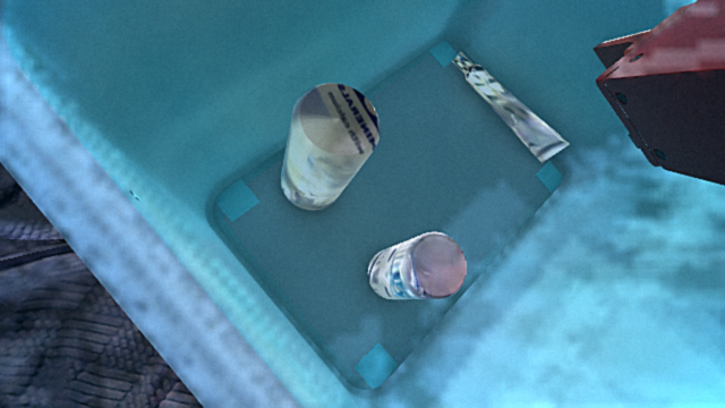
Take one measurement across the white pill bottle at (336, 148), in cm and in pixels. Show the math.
Physical span ≈ 4.1 cm
Endpoints: (287, 140), (370, 155)
Apparent span = √((370 − 287)² + (155 − 140)²) = 84 px
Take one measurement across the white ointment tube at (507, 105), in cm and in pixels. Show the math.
Physical span ≈ 11.6 cm
Endpoints: (456, 54), (556, 153)
Apparent span = √((556 − 456)² + (153 − 54)²) = 141 px
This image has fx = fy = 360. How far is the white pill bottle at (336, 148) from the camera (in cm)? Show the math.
Depth = focal length × physical span ÷ apparent span = 360 × 4.1 ÷ 84 = 17.6 cm
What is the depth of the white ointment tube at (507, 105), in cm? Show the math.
Depth = focal length × physical span ÷ apparent span = 360 × 11.6 ÷ 141 = 29.6 cm
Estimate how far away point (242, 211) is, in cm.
23.5
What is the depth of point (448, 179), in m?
0.284
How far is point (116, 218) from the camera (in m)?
0.065
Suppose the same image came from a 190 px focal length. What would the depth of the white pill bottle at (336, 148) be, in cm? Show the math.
Depth = focal length × physical span ÷ apparent span = 190 × 4.1 ÷ 84 = 9.3 cm
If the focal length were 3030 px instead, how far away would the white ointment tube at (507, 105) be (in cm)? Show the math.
Depth = focal length × physical span ÷ apparent span = 3030 × 11.6 ÷ 141 = 249.3 cm
